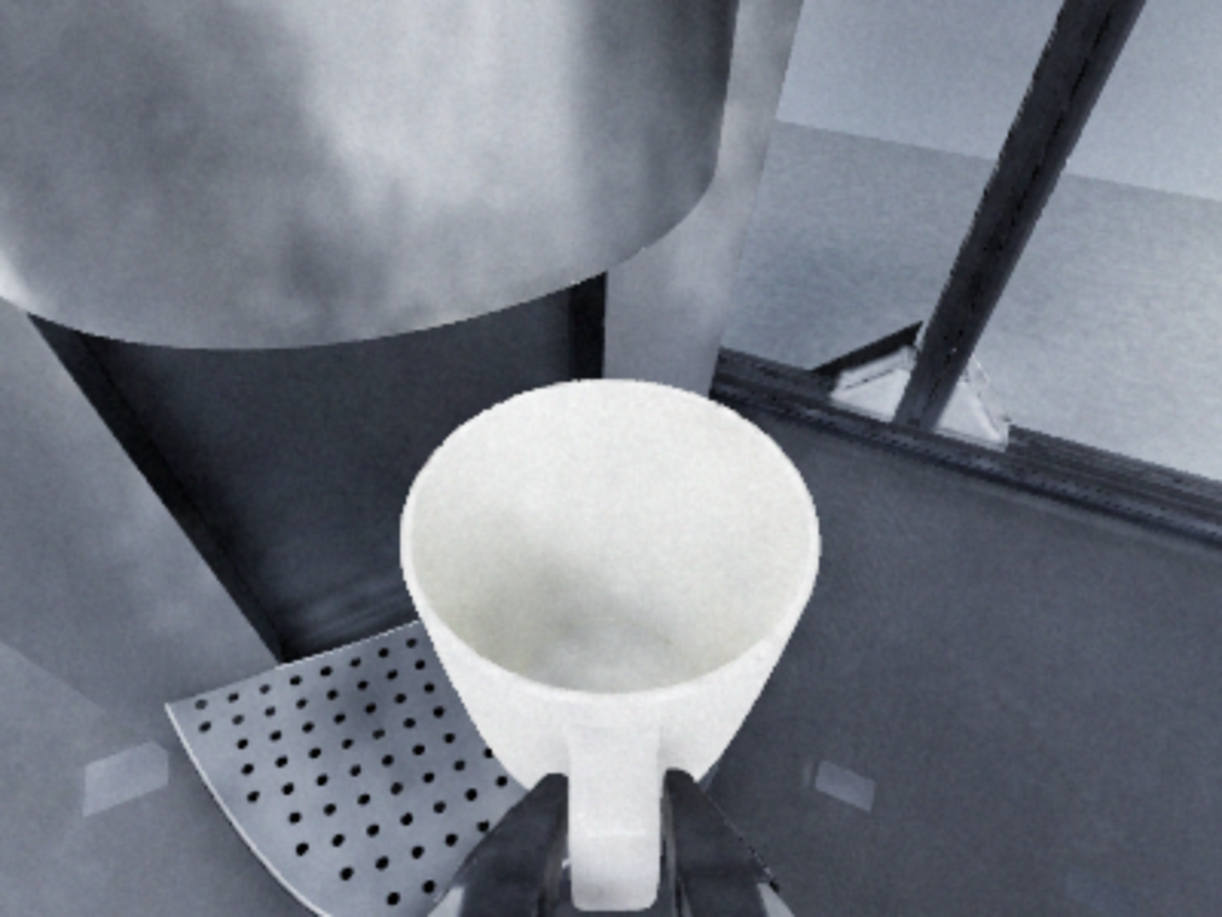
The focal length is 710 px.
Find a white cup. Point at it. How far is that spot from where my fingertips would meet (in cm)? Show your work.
Where the fingertips would meet: at (614, 780), depth ≈ 12.7 cm
White cup: at (612, 563), depth ≈ 20.3 cm
Forward = object depth − fingertip depth = 20.3 − 12.7 = 7.6 cm
Right of the fingertips ≈ 0.1 cm
Down from the fingertips ≈ -3.1 cm
Straight-line distance = √(forward² + right² + down²) = √(7.6² + 0.1² + (-3.1)²) = 8.2 cm
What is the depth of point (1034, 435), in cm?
32.0
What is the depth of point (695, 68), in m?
0.07
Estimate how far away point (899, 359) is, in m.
0.32
